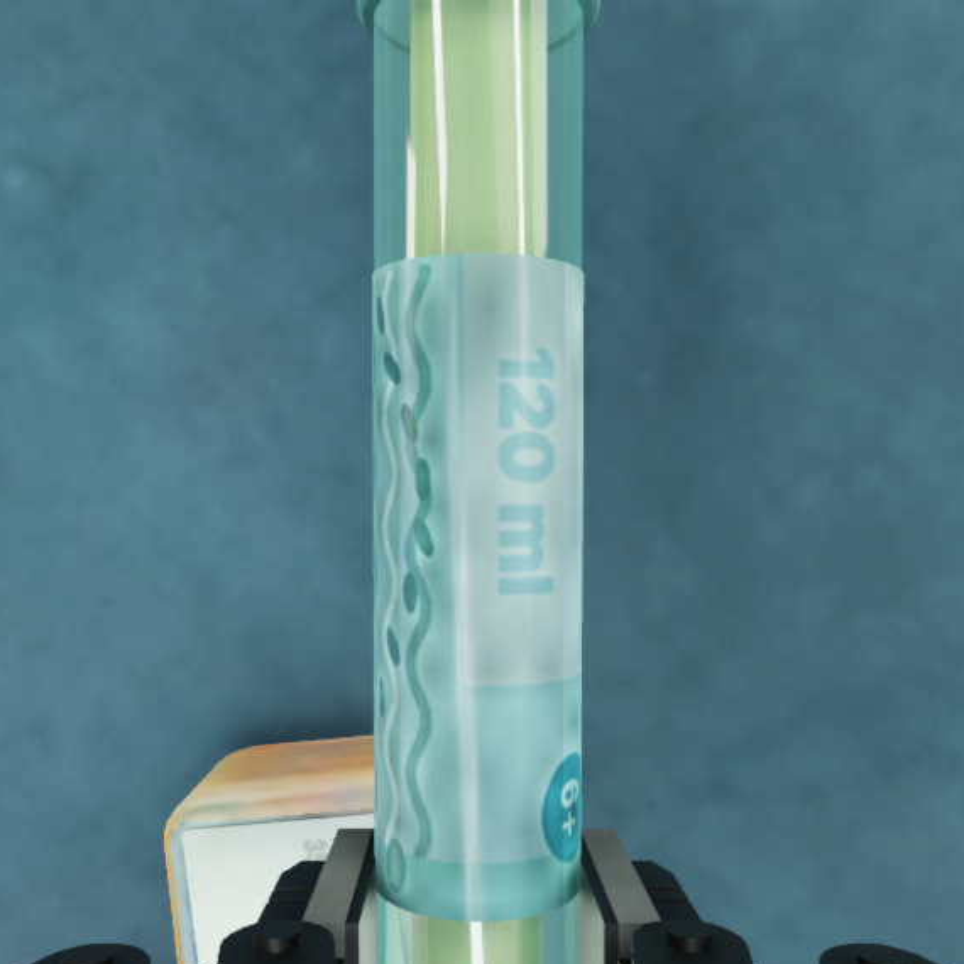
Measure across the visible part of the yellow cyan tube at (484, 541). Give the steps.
Real span ≈ 2.7 cm
Opposite edges: (373, 541), (581, 541)
Apparent span = 581 − 373 = 208 px
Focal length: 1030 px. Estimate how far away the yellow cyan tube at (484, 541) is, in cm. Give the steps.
Distance from the camera = focal length × real span ÷ apparent span = 1030 × 2.7 ÷ 208 = 13.4 cm
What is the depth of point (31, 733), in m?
0.262
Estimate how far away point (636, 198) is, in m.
0.252
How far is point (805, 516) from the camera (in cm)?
25.6
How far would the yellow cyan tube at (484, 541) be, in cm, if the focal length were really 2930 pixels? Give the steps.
Distance from the camera = focal length × real span ÷ apparent span = 2930 × 2.7 ÷ 208 = 38.0 cm
